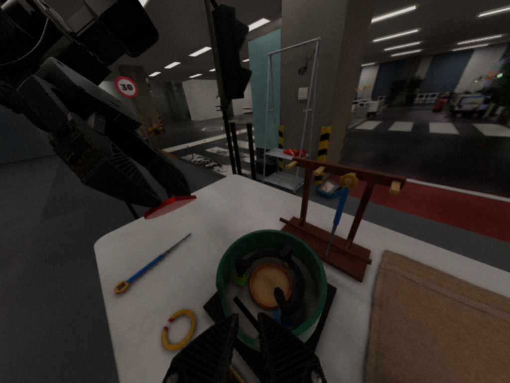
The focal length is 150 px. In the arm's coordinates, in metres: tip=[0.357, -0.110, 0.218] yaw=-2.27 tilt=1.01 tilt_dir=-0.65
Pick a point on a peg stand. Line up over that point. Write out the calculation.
Peg stand: pixel (349, 265)
Going straight down, the gripper lands at: (260, 370)
Offset right in the picture ≈ 0.205 m
Offset up in the picture ≈ 0.154 m
Picture right, in the arm's axes = (cos(yaw), sin(yaw)) = (cos(-2.27), sin(-2.27)) = (-0.644, -0.765)
Picture up, in the arm's axes = (-sin(yaw), cos(yaw)) = (0.765, -0.644)
Move = offset right * picture right + offset up * picture up = 0.205 * (-0.644, -0.765) + 0.154 * (0.765, -0.644) = (-0.014, -0.256) m
Target = tip + move = (0.357, -0.110) + (-0.014, -0.256) = (0.343, -0.366) m
Distance to move = sqrt((-0.014)^2 + (-0.256)^2) = 0.256 m
Lined up to begin with (within 0.02 m)? 0.256 >= 0.02, so no
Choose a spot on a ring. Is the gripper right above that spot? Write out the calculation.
Ring: pixel (174, 348)
Going straight down, the gripper lands at: (260, 370)
Offset right in the picture ≈ -0.144 m
Offset up in the picture ≈ 0.025 m
Picture right, in the arm's axes = (cos(yaw), sin(yaw)) = (cos(-2.27), sin(-2.27)) = (-0.644, -0.765)
Picture up, in the arm's axes = (-sin(yaw), cos(yaw)) = (0.765, -0.644)
Move = offset right * picture right + offset up * picture up = -0.144 * (-0.644, -0.765) + 0.025 * (0.765, -0.644) = (0.112, 0.094) m
Target = tip + move = (0.357, -0.110) + (0.112, 0.094) = (0.469, -0.016) m
Distance to move = sqrt(0.112^2 + 0.094^2) = 0.146 m
Lined up (within 0.02 m)? 0.146 >= 0.02, so no
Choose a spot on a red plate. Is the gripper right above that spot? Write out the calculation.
Red plate: pixel (171, 203)
Going straight down, the gripper lands at: (260, 370)
Offset right in the picture ≈ -0.072 m
Offset up in the picture ≈ 0.069 m
Picture right, in the arm's axes = (cos(yaw), sin(yaw)) = (cos(-2.27), sin(-2.27)) = (-0.644, -0.765)
Picture up, in the arm's axes = (-sin(yaw), cos(yaw)) = (0.765, -0.644)
Move = offset right * picture right + offset up * picture up = -0.072 * (-0.644, -0.765) + 0.069 * (0.765, -0.644) = (0.099, 0.011) m
Target = tip + move = (0.357, -0.110) + (0.099, 0.011) = (0.456, -0.099) m
Distance to move = sqrt(0.099^2 + 0.011^2) = 0.100 m
Lined up (within 0.02 m)? 0.100 >= 0.02, so no
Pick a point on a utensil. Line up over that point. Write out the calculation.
Utensil: pixel (152, 263)
Going straight down, the gripper lands at: (260, 370)
Offset right in the picture ≈ -0.272 m
Offset up in the picture ≈ 0.182 m
Picture right, in the arm's axes = (cos(yaw), sin(yaw)) = (cos(-2.27), sin(-2.27)) = (-0.644, -0.765)
Picture up, in the arm's axes = (-sin(yaw), cos(yaw)) = (0.765, -0.644)
Move = offset right * picture right + offset up * picture up = -0.272 * (-0.644, -0.765) + 0.182 * (0.765, -0.644) = (0.314, 0.091) m
Target = tip + move = (0.357, -0.110) + (0.314, 0.091) = (0.671, -0.019) m
Distance to move = sqrt(0.314^2 + 0.091^2) = 0.327 m
Lined up to begin with (within 0.02 m)? 0.327 >= 0.02, so no
